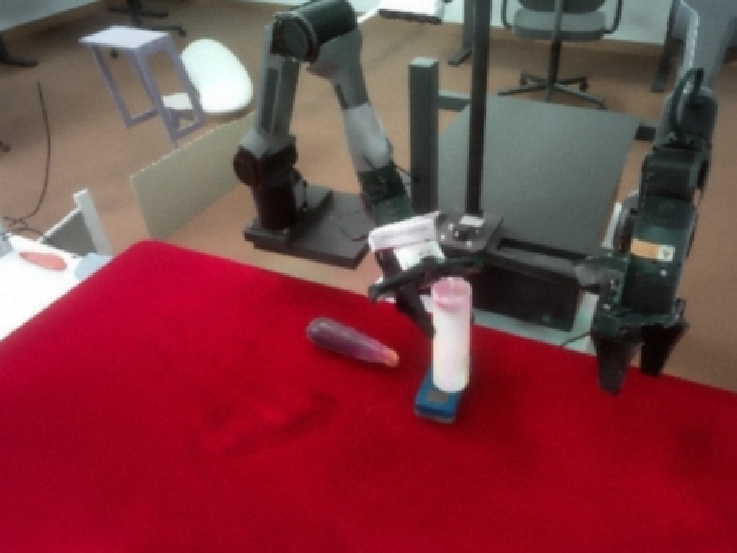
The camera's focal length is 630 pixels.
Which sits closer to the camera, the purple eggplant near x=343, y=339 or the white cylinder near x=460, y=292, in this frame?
The white cylinder

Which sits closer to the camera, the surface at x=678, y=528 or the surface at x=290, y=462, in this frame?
The surface at x=678, y=528

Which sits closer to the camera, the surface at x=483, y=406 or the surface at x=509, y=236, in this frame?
The surface at x=483, y=406

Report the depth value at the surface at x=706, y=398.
Around 33.1 inches

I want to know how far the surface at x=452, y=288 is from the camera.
Around 30.2 inches

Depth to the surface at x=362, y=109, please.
Around 33.2 inches

